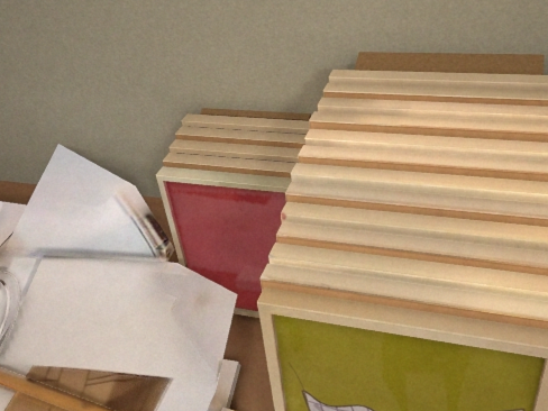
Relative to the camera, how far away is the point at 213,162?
65.0 cm

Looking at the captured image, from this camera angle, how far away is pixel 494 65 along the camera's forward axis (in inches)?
21.05

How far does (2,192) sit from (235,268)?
49.3 centimetres

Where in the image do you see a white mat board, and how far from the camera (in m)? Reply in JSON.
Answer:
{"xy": [93, 332], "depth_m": 0.658}

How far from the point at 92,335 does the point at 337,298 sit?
1.146 feet

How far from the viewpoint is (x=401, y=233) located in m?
0.445

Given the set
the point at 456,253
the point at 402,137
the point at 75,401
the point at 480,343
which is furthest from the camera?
the point at 75,401

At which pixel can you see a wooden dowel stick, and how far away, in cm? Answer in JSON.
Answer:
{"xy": [18, 382], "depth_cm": 62.0}

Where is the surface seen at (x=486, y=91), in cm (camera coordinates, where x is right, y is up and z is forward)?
(18.4, 9.8, 51.2)

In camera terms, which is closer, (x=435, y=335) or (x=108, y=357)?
(x=435, y=335)

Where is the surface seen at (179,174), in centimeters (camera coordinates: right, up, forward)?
(-10.4, 3.4, 64.9)

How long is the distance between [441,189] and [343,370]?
0.160m

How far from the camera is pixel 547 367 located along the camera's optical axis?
376mm

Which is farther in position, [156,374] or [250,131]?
[250,131]

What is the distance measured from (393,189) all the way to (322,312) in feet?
0.403

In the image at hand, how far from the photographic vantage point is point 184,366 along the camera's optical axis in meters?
0.612

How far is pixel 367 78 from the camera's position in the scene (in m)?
0.547

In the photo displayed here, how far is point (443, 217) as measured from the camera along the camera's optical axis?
0.447 metres

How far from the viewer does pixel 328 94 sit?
1.802 ft
